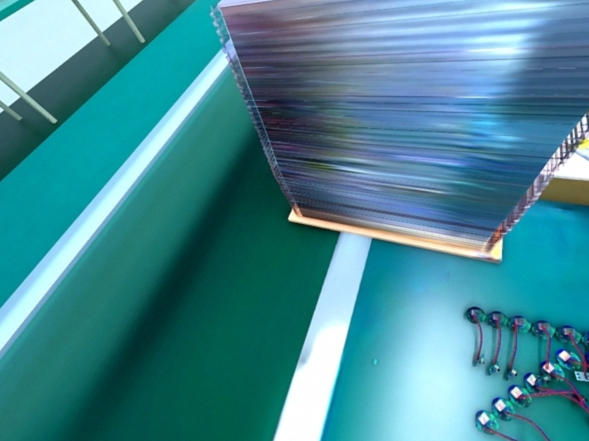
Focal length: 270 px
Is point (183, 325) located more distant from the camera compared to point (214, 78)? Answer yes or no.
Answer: No.
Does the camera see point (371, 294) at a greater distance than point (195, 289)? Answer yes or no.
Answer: No.
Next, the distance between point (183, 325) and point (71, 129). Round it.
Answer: 26 inches.
